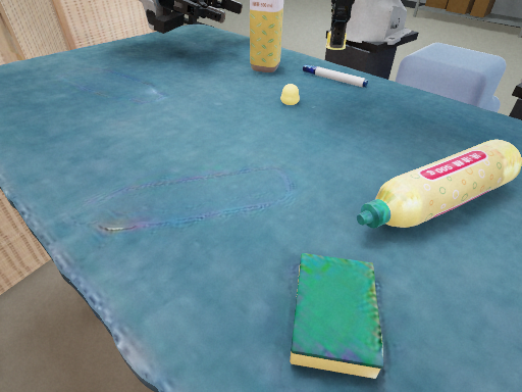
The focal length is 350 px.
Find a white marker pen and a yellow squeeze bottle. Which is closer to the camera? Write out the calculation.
White marker pen: pixel (325, 71), depth ≈ 74.9 cm
Yellow squeeze bottle: pixel (473, 181), depth ≈ 39.7 cm
Comparison: 39.7 < 74.9
Closer to the camera: yellow squeeze bottle
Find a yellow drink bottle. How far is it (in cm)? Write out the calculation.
Location: (271, 45)
Edge pixels: (249, 36), (281, 36)
Size in the image = 281 - 249 = 32 px
Real size ≈ 6.6 cm
Distance = focal length · real size / size in the image = 350 · 6.6 / 32 = 72.2 cm
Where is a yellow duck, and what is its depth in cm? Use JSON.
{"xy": [290, 94], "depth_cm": 63.3}
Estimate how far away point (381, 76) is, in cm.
100.8
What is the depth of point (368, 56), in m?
0.915
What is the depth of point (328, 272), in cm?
32.5
